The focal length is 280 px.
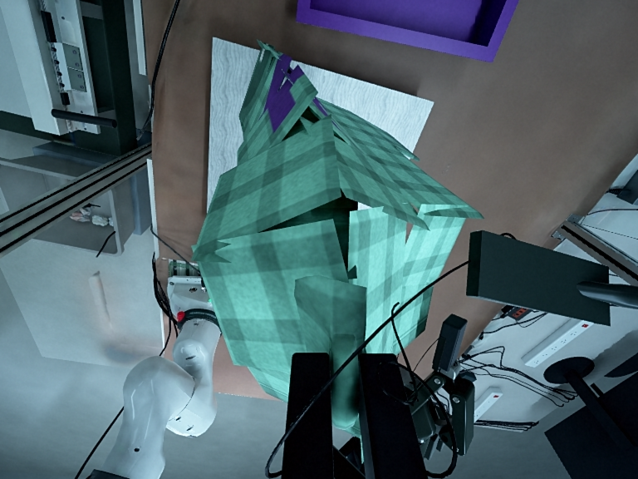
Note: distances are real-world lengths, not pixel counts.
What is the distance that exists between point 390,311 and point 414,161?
0.617m

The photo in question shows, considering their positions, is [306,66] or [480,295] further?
[306,66]

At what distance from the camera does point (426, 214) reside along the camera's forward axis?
19.3cm

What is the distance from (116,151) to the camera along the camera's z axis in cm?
129.0

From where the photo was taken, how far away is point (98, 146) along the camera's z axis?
127.8 cm

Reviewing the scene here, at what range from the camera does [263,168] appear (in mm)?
170

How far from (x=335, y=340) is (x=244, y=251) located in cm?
6.2

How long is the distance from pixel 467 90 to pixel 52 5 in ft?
4.100

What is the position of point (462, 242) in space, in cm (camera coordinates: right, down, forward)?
(44.1, 0.9, 85.1)

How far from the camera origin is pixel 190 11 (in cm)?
55.0

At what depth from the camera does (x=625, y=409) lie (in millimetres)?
1027

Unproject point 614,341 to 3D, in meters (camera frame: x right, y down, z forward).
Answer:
(1.204, 0.415, 1.128)

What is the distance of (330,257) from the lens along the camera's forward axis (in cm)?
11.7

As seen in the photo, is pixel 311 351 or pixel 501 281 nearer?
pixel 501 281

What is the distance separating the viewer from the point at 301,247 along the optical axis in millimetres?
122

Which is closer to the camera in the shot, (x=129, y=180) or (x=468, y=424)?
(x=468, y=424)

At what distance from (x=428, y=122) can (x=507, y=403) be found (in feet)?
4.939

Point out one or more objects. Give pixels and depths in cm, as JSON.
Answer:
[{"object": "power strip", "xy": [548, 344], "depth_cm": 109.5}]
